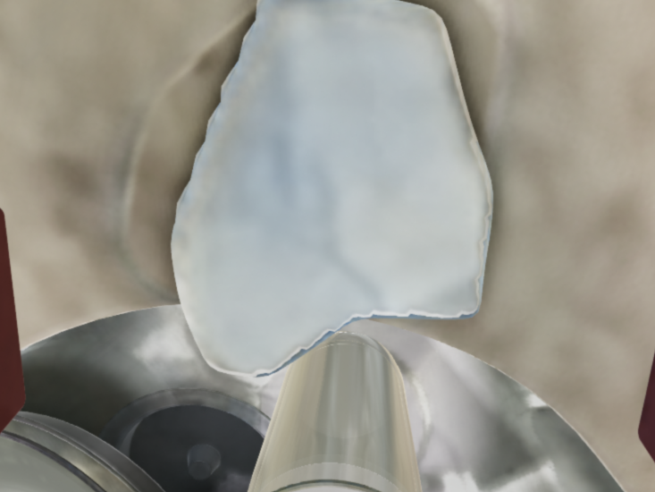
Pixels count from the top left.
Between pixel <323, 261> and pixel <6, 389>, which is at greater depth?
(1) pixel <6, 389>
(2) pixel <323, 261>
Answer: (2)
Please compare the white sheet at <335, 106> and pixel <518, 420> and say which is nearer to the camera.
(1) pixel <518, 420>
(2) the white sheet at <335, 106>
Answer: (2)
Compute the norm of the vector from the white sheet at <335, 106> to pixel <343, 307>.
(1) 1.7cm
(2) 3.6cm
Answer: (2)
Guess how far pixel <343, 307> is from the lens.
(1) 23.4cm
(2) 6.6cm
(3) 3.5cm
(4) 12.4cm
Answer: (4)
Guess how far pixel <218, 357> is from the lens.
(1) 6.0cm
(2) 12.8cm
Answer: (2)
